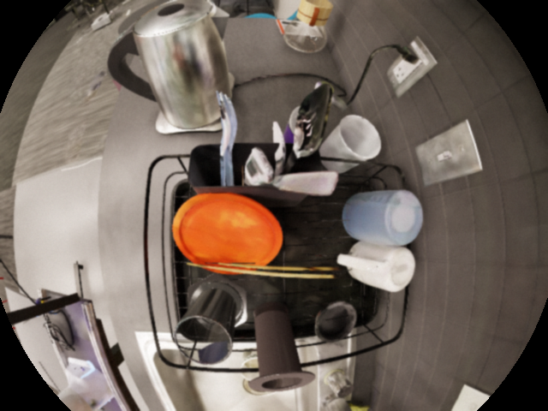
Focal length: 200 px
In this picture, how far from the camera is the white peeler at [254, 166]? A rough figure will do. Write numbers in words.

Eight inches

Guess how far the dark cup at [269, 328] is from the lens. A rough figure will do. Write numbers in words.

Nine inches

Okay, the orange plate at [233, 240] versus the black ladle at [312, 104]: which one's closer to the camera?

The black ladle

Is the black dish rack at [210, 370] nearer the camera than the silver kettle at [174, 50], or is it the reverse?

The silver kettle

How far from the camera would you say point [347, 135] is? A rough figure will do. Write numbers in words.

Fifteen inches

